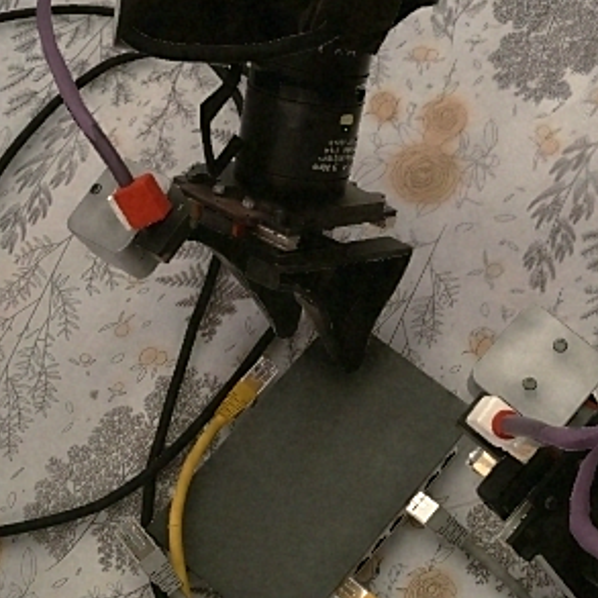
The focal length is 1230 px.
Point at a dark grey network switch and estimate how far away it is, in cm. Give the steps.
Location: (360, 447)
Edges: (219, 595), (411, 361)
Apparent span = √((411 - 219)² + (595 - 361)²) = 303 px
Real span ≈ 15.8 cm
Distance from the camera = focal length × real span / apparent span = 1230 × 15.8 / 303 = 64.1 cm
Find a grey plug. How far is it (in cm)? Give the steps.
Location: (141, 547)
Edges: (123, 522), (174, 591)
Apparent span = √((174 - 123)² + (591 - 522)²) = 86 px
Real span ≈ 4.4 cm
Distance from the camera = focal length × real span / apparent span = 1230 × 4.4 / 86 = 62.9 cm
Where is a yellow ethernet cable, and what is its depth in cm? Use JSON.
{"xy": [174, 543], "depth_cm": 62.7}
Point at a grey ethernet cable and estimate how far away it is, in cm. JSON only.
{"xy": [474, 547], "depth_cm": 63.4}
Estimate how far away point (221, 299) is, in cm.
72.0
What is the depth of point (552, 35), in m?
0.78
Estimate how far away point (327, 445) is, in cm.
65.1
